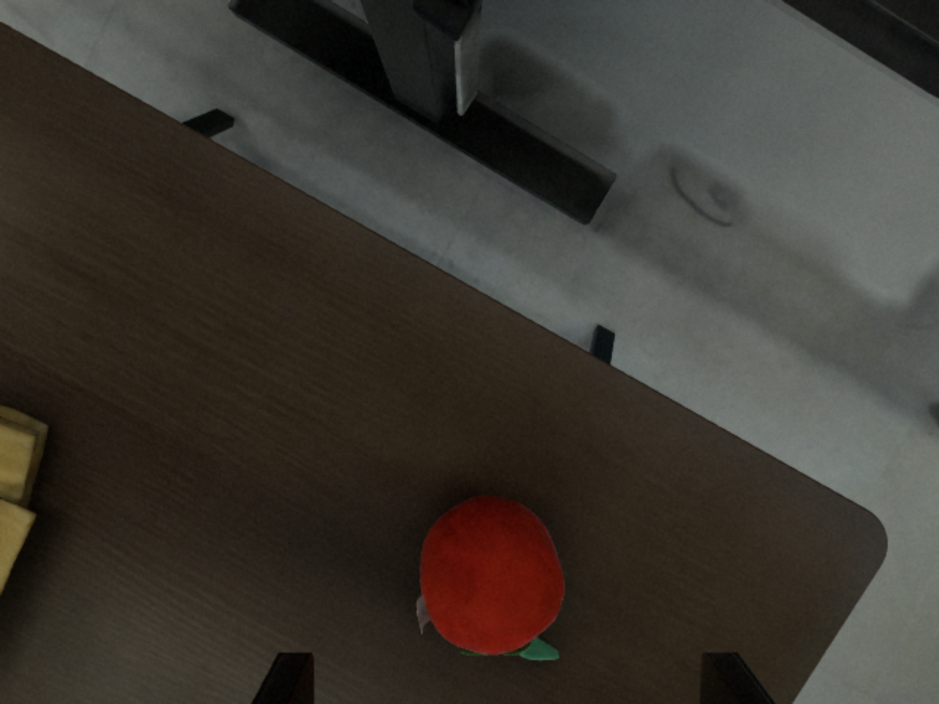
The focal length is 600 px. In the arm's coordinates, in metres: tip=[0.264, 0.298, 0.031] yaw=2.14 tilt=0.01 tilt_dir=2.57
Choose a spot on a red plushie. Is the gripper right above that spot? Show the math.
Red plushie: pixel (489, 541)
Where the gripper would land: (495, 576)
Error right in the picture ≈ -0.002 m
Error up in the picture ≈ 0.008 m
Picture right, in the arm's axes = (cos(yaw), sin(yaw)) = (cos(2.14), sin(2.14)) = (-0.539, 0.842)
Picture up, in the arm's axes = (-sin(yaw), cos(yaw)) = (-0.842, -0.539)
Move = error right * picture right + error up * picture up = -0.002 * (-0.539, 0.842) + 0.008 * (-0.842, -0.539) = (-0.006, -0.006) m
Target = tip + move = (0.264, 0.298) + (-0.006, -0.006) = (0.258, 0.292) m
Distance to move = sqrt((-0.006)^2 + (-0.006)^2) = 0.008 m
Lined up (within 0.02 m)? 0.008 < 0.02, so yes
